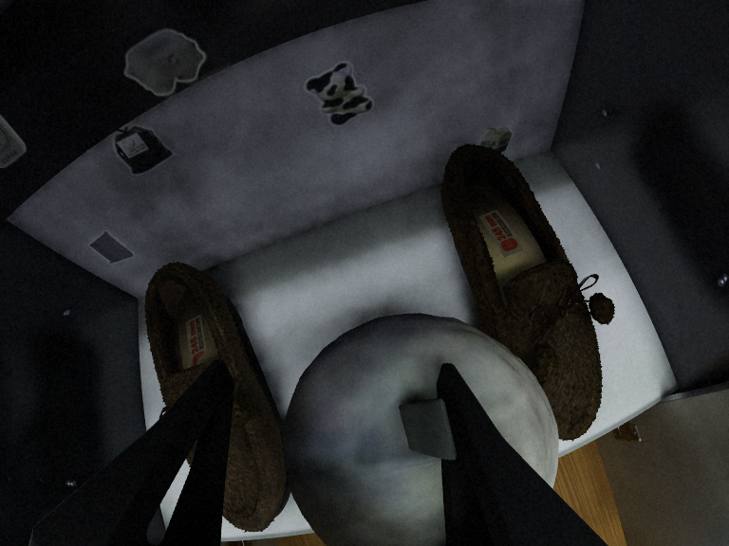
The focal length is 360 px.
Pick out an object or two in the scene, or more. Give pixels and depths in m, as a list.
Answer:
- brown plush slipper (511, 308): 0.222 m

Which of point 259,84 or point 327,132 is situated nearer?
point 259,84

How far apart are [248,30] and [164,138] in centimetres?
10.0

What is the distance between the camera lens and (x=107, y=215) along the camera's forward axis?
25.5 centimetres

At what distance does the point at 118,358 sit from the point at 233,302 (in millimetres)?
144

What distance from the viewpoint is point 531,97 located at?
27.3cm

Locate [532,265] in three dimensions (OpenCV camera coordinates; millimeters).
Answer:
(135, -6, 271)

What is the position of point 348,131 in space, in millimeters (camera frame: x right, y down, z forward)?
(-12, -109, 266)

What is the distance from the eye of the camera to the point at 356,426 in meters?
0.11

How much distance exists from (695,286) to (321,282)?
0.32m

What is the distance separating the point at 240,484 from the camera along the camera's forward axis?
220 mm

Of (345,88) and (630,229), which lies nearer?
(345,88)

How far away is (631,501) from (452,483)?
41.9 centimetres

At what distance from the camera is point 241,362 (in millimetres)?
272

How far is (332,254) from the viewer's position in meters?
0.35

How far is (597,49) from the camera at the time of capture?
0.670 ft

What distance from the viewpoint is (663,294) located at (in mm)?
232
